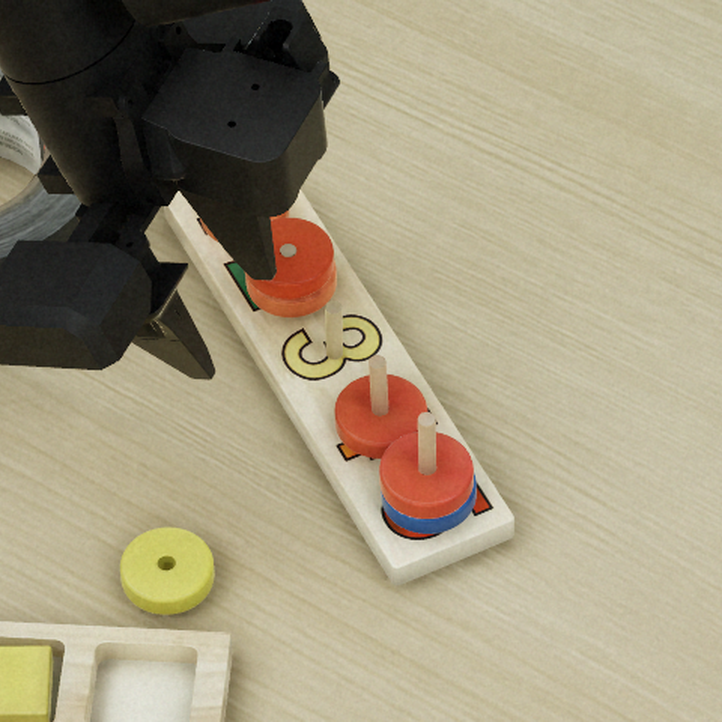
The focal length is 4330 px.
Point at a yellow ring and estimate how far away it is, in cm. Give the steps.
Pixel: (164, 578)
Opposite edges: (120, 571), (213, 571)
Size in pixels = 213 − 120 = 93 px
Real size ≈ 3.6 cm
Depth = focal length × real size / size in pixels = 4330 × 3.6 / 93 = 167.6 cm
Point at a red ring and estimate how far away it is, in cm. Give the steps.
Pixel: (415, 486)
Opposite edges: (379, 475), (473, 475)
Size in pixels = 473 − 379 = 94 px
Real size ≈ 3.7 cm
Depth = focal length × real size / size in pixels = 4330 × 3.7 / 94 = 170.4 cm
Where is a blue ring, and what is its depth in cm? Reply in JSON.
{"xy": [441, 525], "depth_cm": 168.1}
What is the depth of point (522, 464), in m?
1.724
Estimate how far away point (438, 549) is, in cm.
168.1
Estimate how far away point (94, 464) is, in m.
1.723
